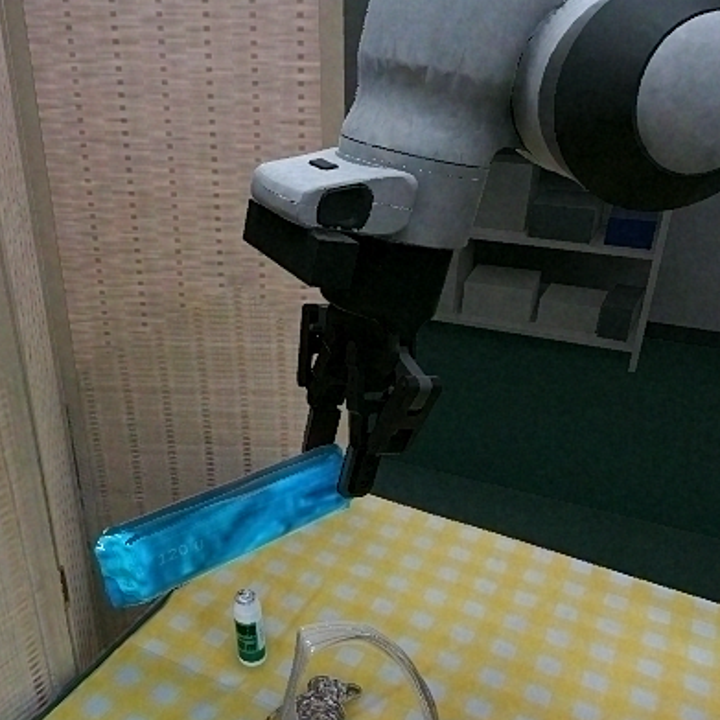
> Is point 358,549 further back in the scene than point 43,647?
yes
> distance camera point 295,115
about 1116 mm
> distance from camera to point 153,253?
about 1181 mm
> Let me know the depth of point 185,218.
about 1163 mm
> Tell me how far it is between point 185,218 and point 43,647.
about 639 mm
